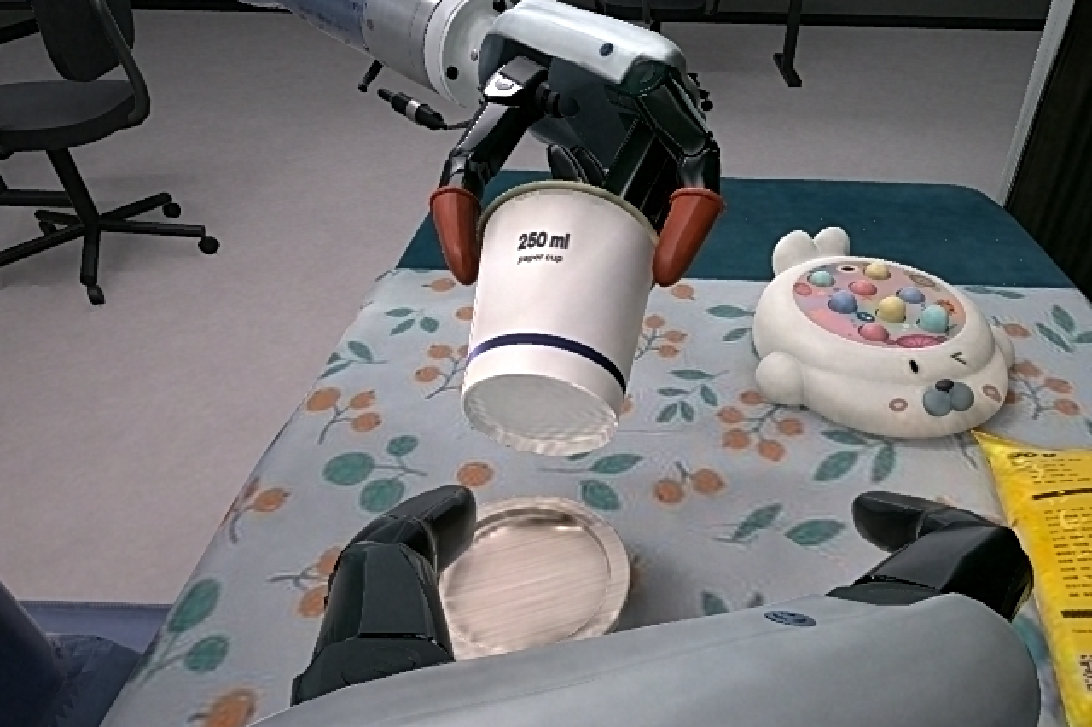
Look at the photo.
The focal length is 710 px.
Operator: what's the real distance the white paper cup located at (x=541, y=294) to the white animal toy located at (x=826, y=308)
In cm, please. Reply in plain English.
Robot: As the crow flies, the white paper cup located at (x=541, y=294) to the white animal toy located at (x=826, y=308) is 41.2 cm.
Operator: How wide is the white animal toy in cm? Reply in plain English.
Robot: For the white animal toy, the width is 20.8 cm.
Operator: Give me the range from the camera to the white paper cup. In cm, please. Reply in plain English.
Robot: The white paper cup appears at a camera distance of 22.9 cm.
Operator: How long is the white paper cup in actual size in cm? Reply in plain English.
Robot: The actual length of the white paper cup is close to 9.8 cm.
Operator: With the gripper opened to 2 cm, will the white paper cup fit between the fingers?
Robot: Nope.
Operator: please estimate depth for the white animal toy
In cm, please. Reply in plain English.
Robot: The distance between the camera and the white animal toy comes out to 59.3 cm.
